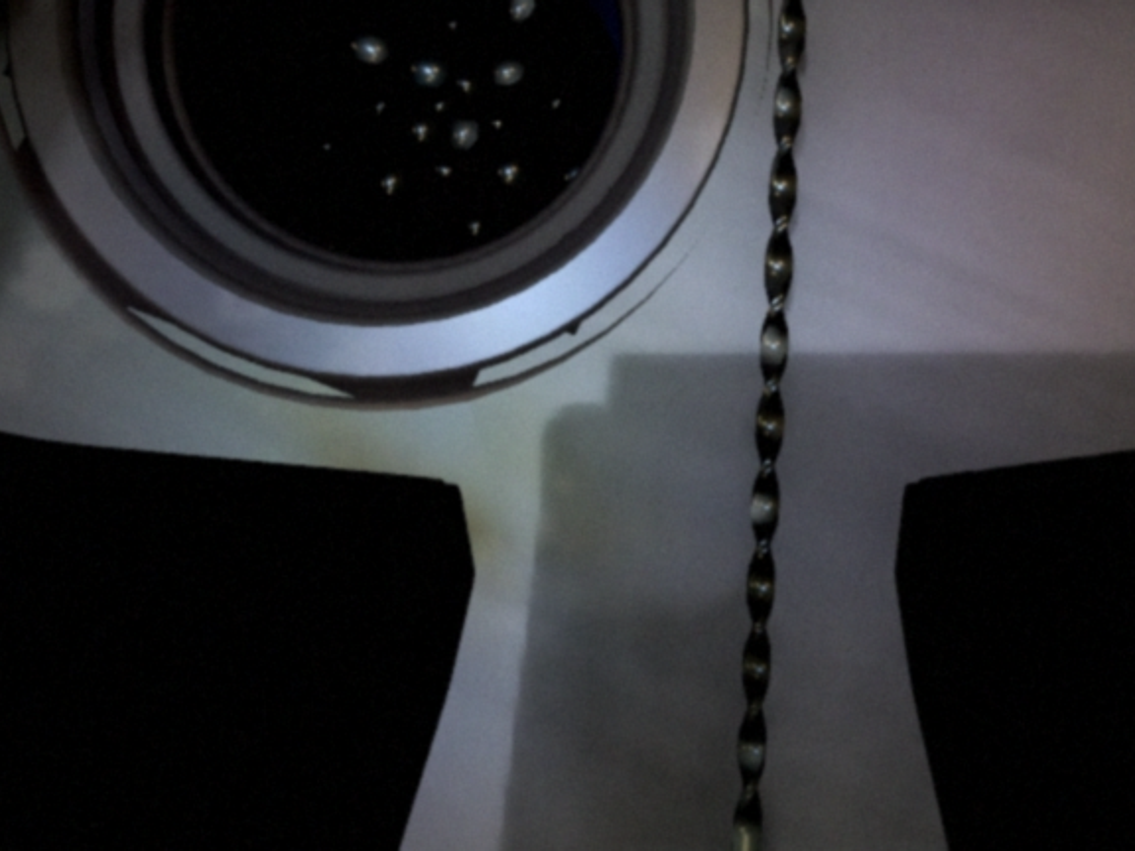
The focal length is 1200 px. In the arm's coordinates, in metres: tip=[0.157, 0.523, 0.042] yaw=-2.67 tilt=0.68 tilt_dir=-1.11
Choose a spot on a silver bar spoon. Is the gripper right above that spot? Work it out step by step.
Silver bar spoon: pixel (795, 22)
Spot straight below the gripper: (693, 497)
Offset right in the image ≈ 0.014 m
Offset up in the image ≈ 0.067 m
Image right, in the arm's axes = (cos(yaw), sin(yaw)) = (cos(-2.67), sin(-2.67)) = (-0.891, -0.454)
Image up, in the arm's axes = (-sin(yaw), cos(yaw)) = (0.454, -0.891)
Move = offset right · image right + offset up · image up = 0.014 · (-0.891, -0.454) + 0.067 · (0.454, -0.891) = (0.018, -0.066) m
New position = tip + move = (0.157, 0.523) + (0.018, -0.066) = (0.175, 0.457) m
Length of the move = √(0.018² + (-0.066)²) = 0.068 m
Lined up (within 0.02 m)? 0.068 ≥ 0.02, so no
